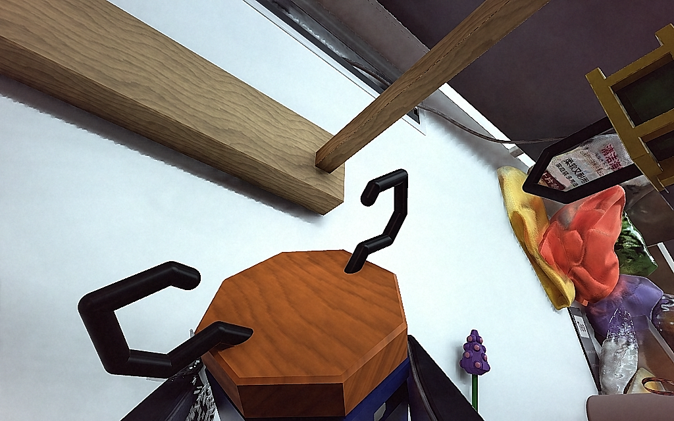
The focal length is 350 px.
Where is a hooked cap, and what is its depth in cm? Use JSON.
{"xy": [316, 342], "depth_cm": 7.9}
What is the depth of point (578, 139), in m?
0.130
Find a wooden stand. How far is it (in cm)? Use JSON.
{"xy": [305, 169], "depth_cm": 28.3}
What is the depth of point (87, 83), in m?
0.203
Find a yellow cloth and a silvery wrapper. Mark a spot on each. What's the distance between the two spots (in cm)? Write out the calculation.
Yellow cloth: at (525, 215), depth: about 58.3 cm
Silvery wrapper: at (623, 345), depth: about 55.3 cm
Gap in the image plane: about 24.8 cm
Depth gap = 58.3 - 55.3 = 3.0 cm
Distance = sqrt(gap in the image plane^2 + depth gap^2) = sqrt(24.8^2 + 3.0^2) = 25.0 cm
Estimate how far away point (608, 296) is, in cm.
62.3
